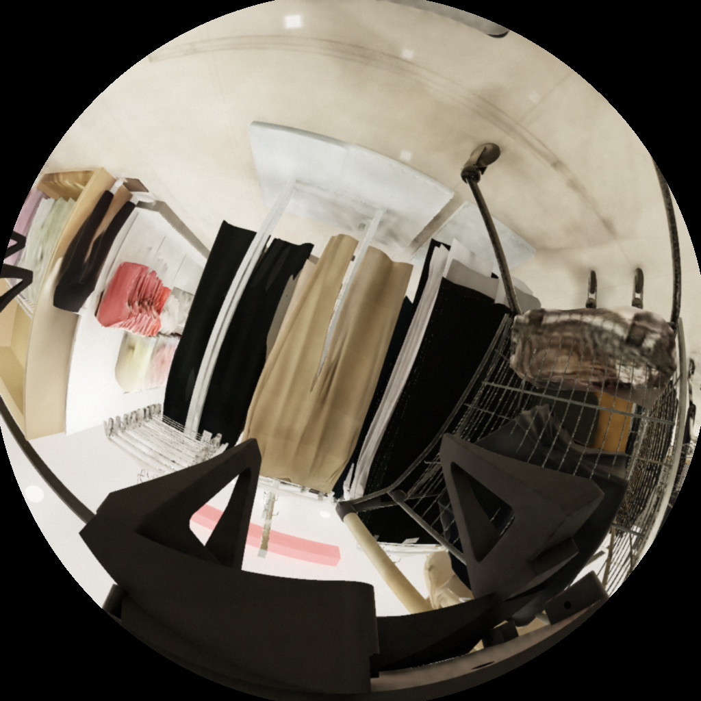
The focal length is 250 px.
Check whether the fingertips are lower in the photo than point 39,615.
nope

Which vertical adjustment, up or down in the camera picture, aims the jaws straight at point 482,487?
down

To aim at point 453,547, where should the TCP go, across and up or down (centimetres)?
16.3 centimeters to the right; 30.2 centimeters down

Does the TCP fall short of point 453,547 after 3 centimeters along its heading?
yep

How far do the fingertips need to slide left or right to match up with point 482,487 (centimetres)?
21.0 centimeters to the right

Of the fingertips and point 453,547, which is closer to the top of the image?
the fingertips

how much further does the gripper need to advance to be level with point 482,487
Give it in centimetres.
roughly 13.0 centimeters

